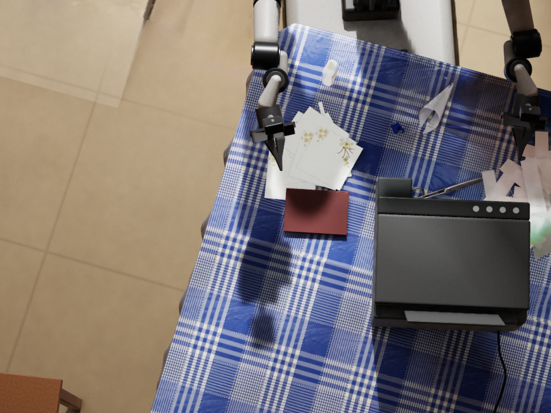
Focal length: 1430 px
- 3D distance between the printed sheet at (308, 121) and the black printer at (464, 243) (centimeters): 51
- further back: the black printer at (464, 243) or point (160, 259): point (160, 259)
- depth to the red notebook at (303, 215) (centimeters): 340
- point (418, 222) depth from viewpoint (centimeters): 323
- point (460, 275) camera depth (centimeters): 320
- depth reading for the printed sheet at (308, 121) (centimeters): 346
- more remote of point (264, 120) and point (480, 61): point (480, 61)
